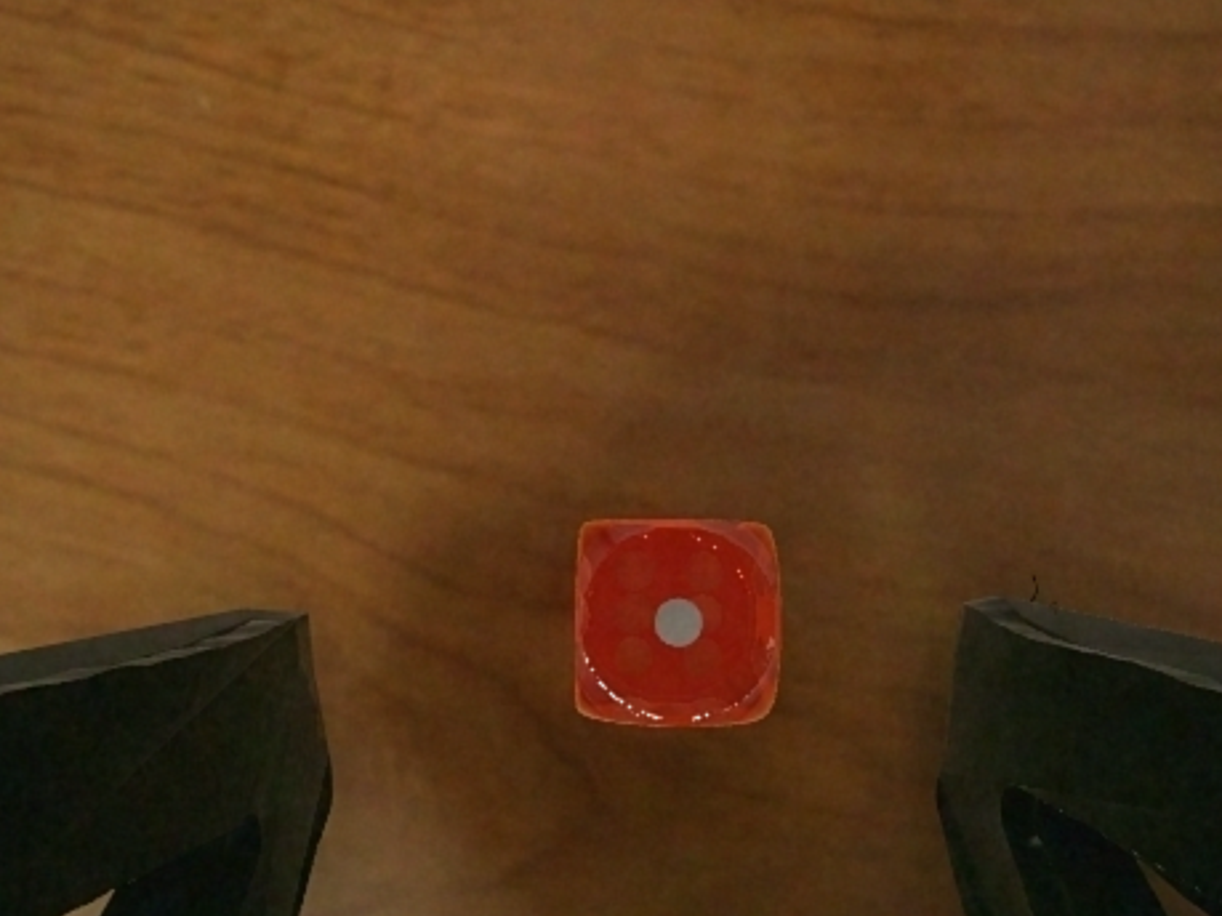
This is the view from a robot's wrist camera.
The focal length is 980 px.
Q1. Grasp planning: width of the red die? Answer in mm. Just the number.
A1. 16

